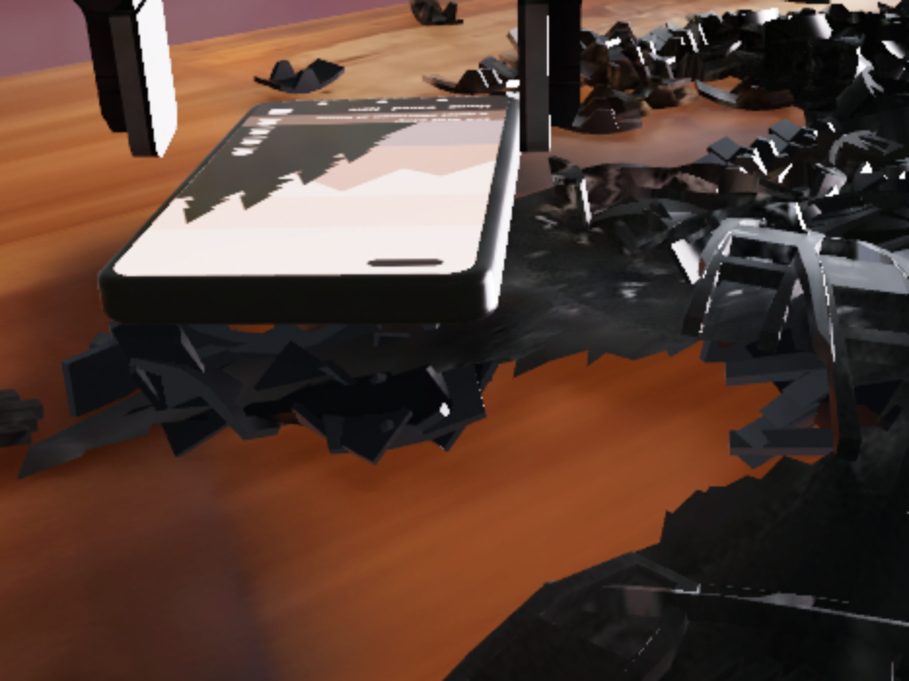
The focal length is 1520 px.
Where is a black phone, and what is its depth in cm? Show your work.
Position in the image: (296, 244)
Opposite edges: (157, 210), (511, 210)
Apparent size = 511 - 157 = 354 px
Real size ~ 7.9 cm
Depth = focal length * real size / apparent size = 1520 * 7.9 / 354 = 33.9 cm
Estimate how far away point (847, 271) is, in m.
0.295
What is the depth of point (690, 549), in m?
0.248
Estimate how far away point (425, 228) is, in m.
0.318
